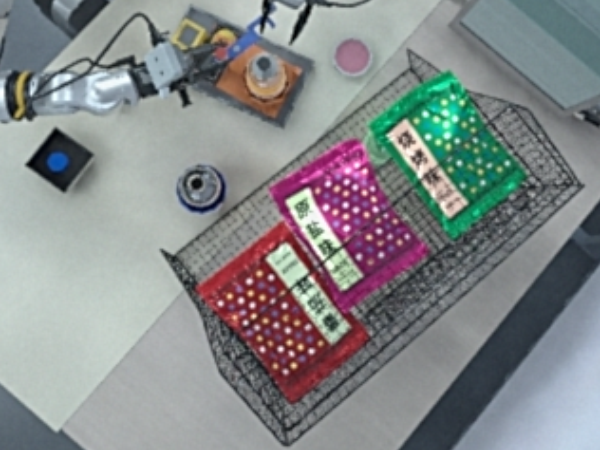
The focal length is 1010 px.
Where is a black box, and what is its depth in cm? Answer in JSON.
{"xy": [67, 183], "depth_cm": 159.2}
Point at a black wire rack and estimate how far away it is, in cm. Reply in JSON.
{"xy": [517, 202], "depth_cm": 153.2}
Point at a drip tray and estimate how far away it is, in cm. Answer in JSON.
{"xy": [278, 122], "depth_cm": 165.1}
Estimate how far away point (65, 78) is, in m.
1.339
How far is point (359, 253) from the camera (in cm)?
138.2
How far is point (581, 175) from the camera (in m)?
1.713
